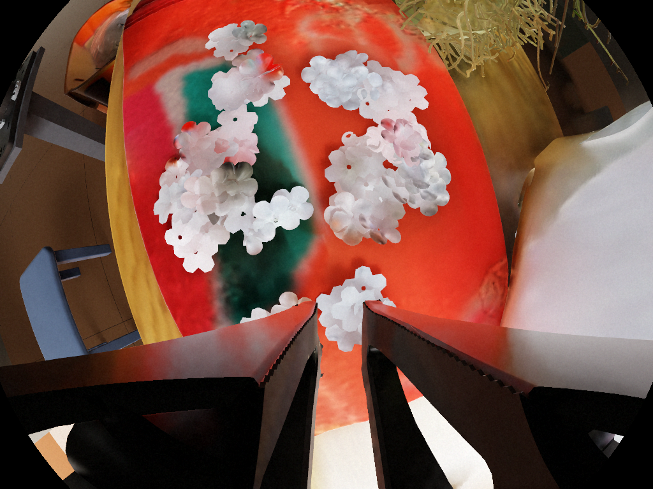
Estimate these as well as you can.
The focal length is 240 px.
the spot at (539, 146) or the stool at pixel (63, 324) in front = spot at (539, 146)
the spot at (340, 467) distance to camera (centimetres) = 14
farther target (the spot at (421, 356), the spot at (430, 9)) = spot at (430, 9)
camera-nearest of the spot at (460, 286) and the spot at (564, 296) = spot at (564, 296)
the spot at (424, 84) depth (from camera) (centimetres) = 12
